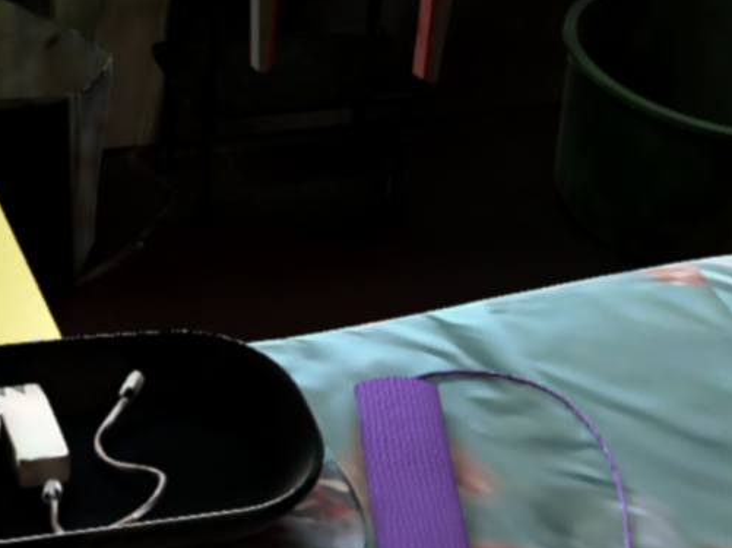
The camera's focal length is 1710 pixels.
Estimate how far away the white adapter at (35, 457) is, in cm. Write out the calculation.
Physical size ≈ 3.6 cm
Opposite edges: (11, 468), (65, 445)
Size in the image = √((65 - 11)² + (468 - 445)²) = 59 px
Depth = focal length · physical size / size in the image = 1710 · 3.6 / 59 = 104.3 cm
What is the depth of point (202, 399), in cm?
111.1
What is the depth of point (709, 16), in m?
2.186
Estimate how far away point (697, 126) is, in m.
1.868
